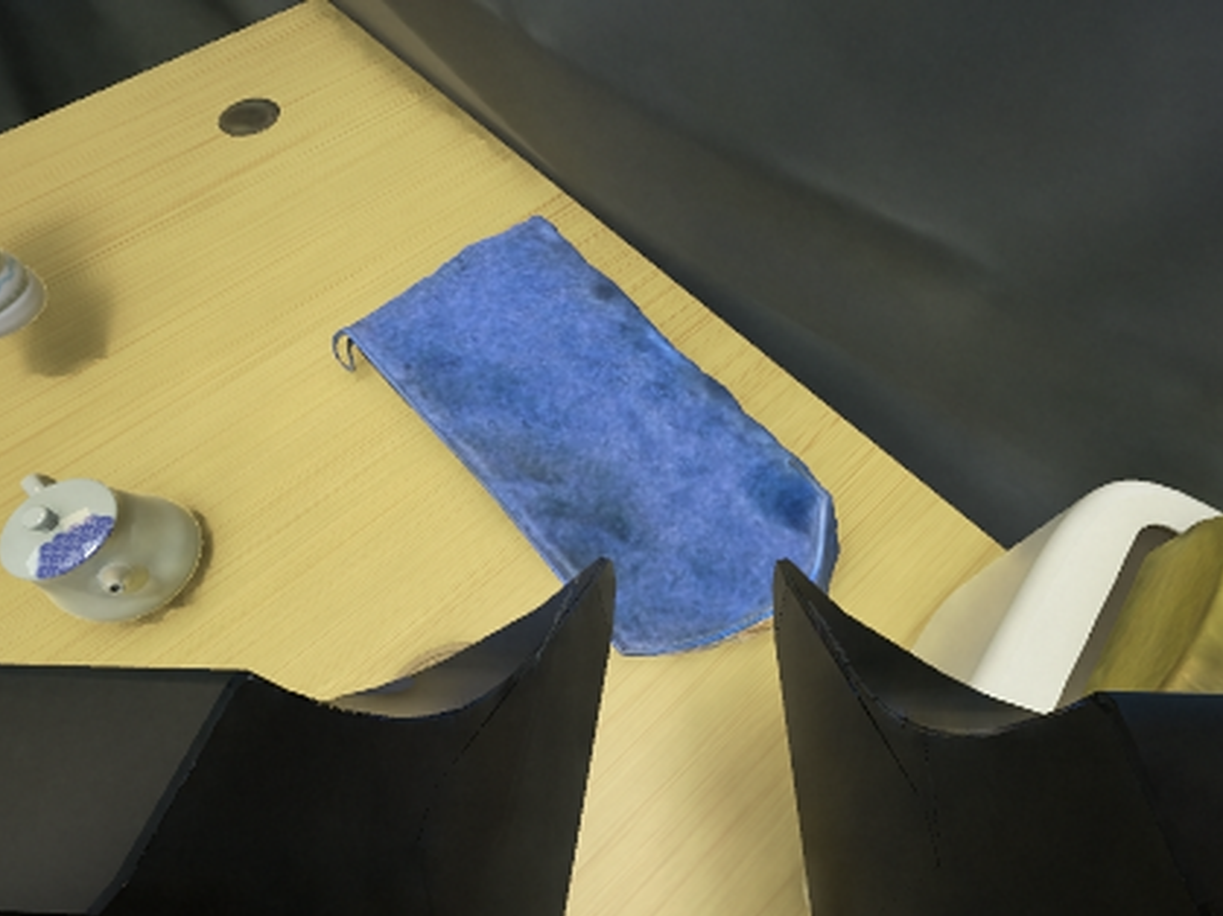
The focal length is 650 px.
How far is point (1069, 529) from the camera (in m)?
0.27
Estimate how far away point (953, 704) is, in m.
0.07
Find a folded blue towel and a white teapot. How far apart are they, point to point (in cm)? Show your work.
Folded blue towel: pixel (684, 468), depth ~ 43.2 cm
White teapot: pixel (138, 546), depth ~ 39.1 cm
Offset in the image plane ~ 33.3 cm
Depth offset = 43.2 - 39.1 = 4.1 cm
Distance = sqrt(offset in the image plane**2 + depth offset**2) = sqrt(33.3**2 + 4.1**2) = 33.6 cm
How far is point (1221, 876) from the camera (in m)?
0.03
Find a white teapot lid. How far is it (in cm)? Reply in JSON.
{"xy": [86, 514], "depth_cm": 37.3}
